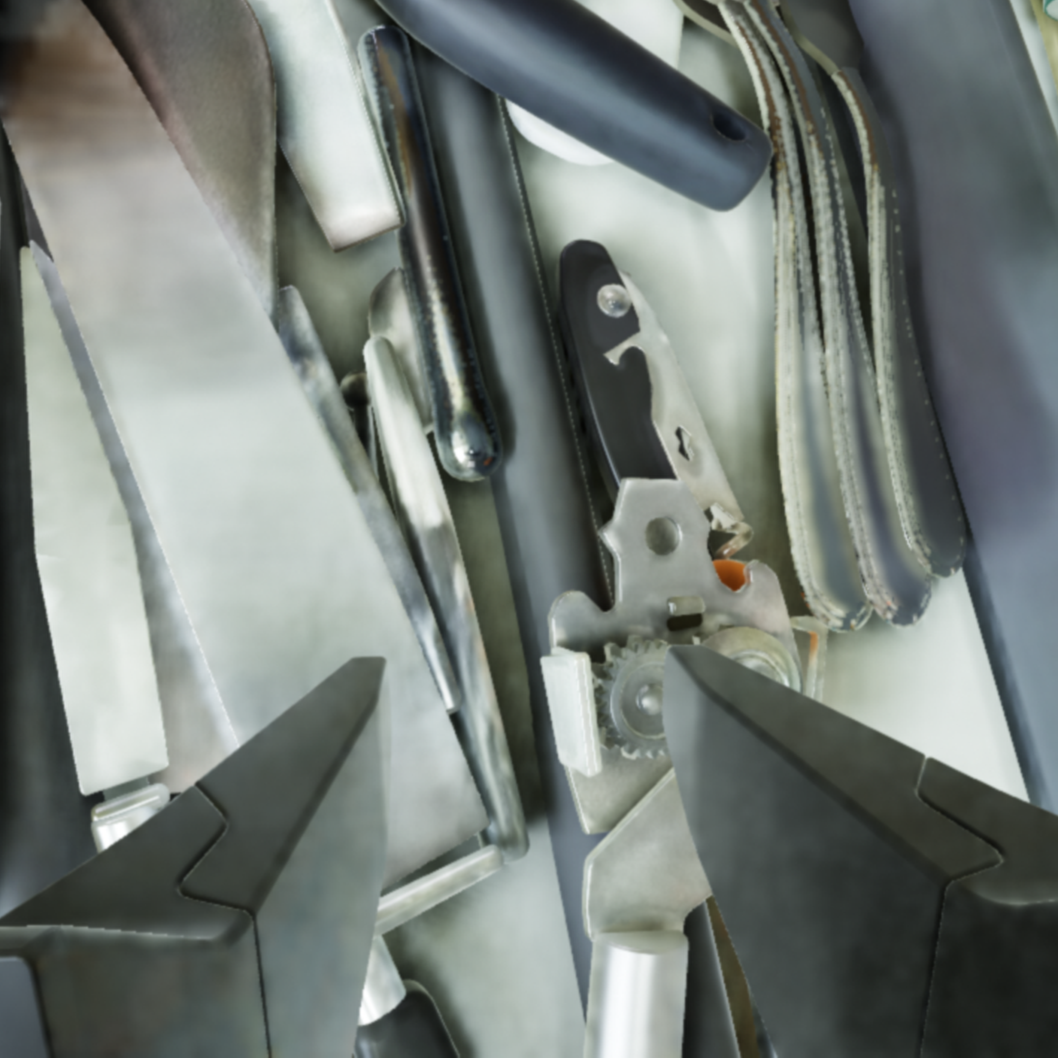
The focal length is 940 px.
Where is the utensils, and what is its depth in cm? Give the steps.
Position in the image: (308, 602)
Endpoints: (121, 441), (295, 371)
Size in pixels = √((295 − 121)² + (441 − 371)²) = 188 px
True size ≈ 3.6 cm
Depth = focal length × true size ÷ size in pixels = 940 × 3.6 ÷ 188 = 18.0 cm
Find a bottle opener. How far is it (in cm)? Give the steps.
Position in the image: (611, 314)
Endpoints: (586, 428), (687, 383)
Size in pixels = √((687 − 586)² + (428 − 383)²) = 111 px
True size ≈ 2.4 cm
Depth = focal length × true size ÷ size in pixels = 940 × 2.4 ÷ 111 = 20.3 cm
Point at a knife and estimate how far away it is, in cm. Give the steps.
Position in the image: (84, 536)
Endpoints: (38, 267), (124, 783)
Size in pixels = √((124 − 38)² + (783 − 267)²) = 523 px
True size ≈ 9.6 cm
Depth = focal length × true size ÷ size in pixels = 940 × 9.6 ÷ 523 = 17.3 cm
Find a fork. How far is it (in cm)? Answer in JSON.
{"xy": [915, 485], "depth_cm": 21.3}
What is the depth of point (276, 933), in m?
0.060
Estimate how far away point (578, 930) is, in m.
0.187
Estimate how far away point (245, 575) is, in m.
0.177
